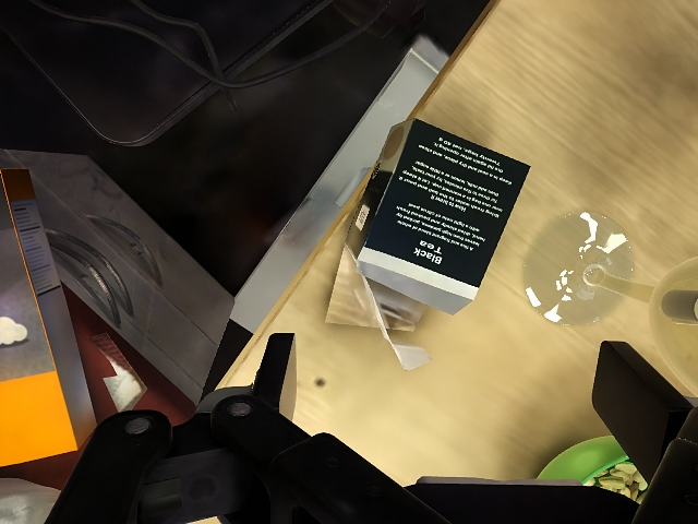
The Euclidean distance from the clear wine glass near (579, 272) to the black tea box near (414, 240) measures 0.134 m.
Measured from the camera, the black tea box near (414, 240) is 0.281 m away.
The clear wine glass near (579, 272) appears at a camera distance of 0.347 m.
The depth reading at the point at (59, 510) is 0.081 m.
